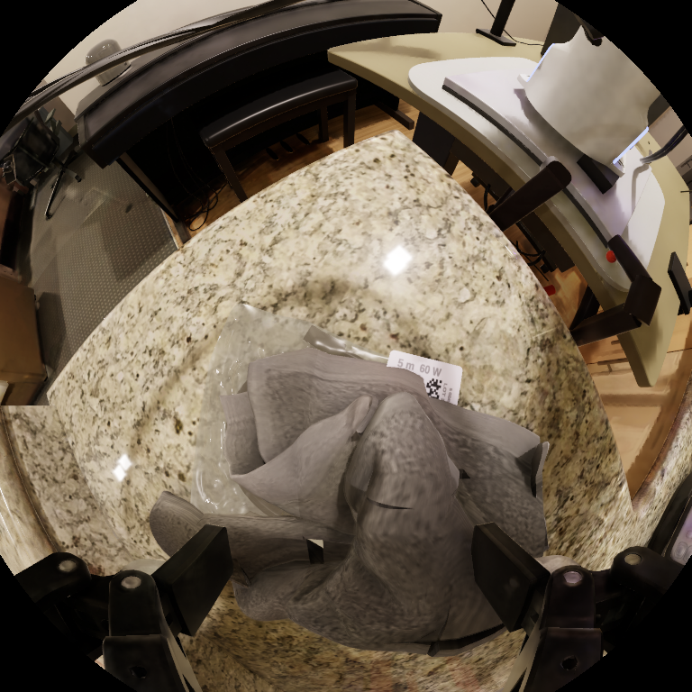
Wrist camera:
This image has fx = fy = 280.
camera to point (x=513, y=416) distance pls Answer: 7.2 inches
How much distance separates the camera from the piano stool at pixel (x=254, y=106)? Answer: 25.6 inches
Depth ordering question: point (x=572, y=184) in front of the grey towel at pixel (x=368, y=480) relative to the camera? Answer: no
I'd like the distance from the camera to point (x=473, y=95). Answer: 8.1 inches
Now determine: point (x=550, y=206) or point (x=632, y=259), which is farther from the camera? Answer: point (x=550, y=206)
